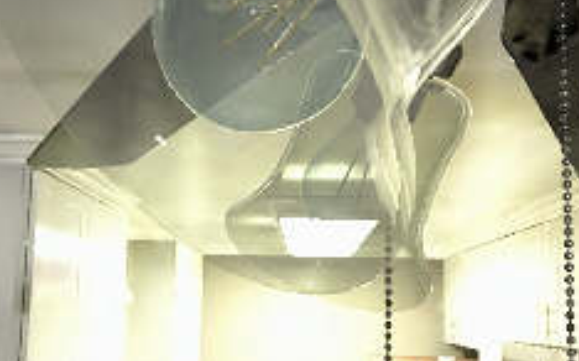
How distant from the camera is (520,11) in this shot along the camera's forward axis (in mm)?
370

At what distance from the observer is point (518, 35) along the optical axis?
39.4cm

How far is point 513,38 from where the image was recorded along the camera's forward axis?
1.299ft

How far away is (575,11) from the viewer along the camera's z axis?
1.284 ft
